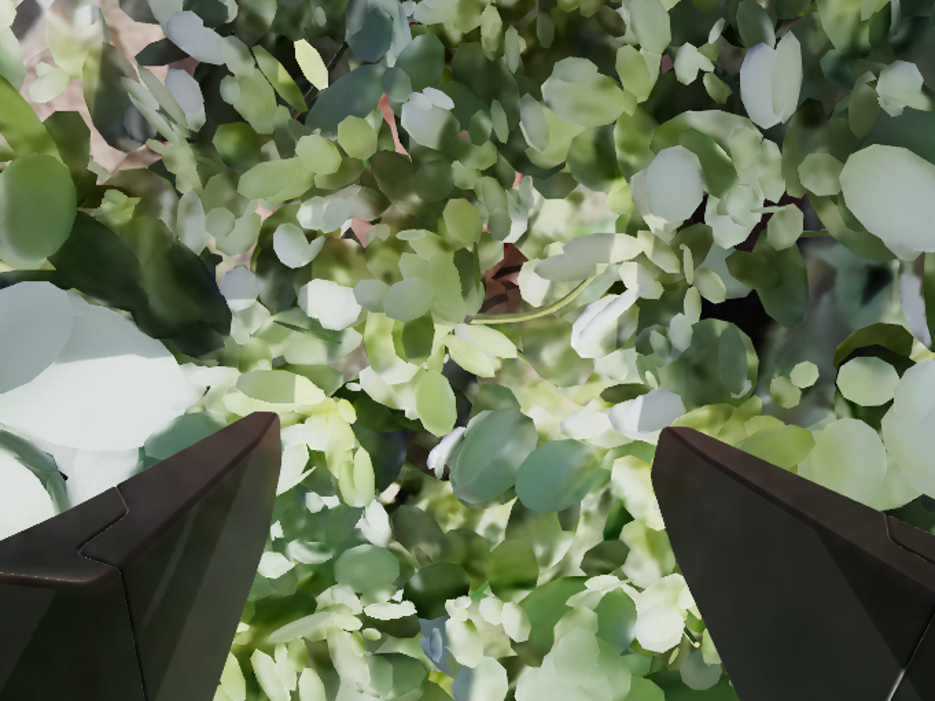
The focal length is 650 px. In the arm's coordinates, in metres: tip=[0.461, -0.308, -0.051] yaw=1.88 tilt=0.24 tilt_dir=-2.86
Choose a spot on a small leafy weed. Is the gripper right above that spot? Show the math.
Small leafy weed: at (408, 379)
Going straight down, the gripper lands at: (448, 399)
Gap right in the picture ≈ -0.010 m
Gap up in the picture ≈ 0.008 m
Picture right, in the arm's axes = (cos(yaw), sin(yaw)) = (cos(1.88), sin(1.88)) = (-0.304, 0.953)
Picture up, in the arm's axes = (-sin(yaw), cos(yaw)) = (-0.953, -0.304)
Move = gap right × picture right + gap up × picture up = -0.010 × (-0.304, 0.953) + 0.008 × (-0.953, -0.304) = (-0.005, -0.012) m
New position = tip + move = (0.461, -0.308) + (-0.005, -0.012) = (0.456, -0.320) m
Distance to move = √((-0.005)² + (-0.012)²) = 0.013 m
Lined up (within 0.02 m)? 0.013 < 0.02, so yes
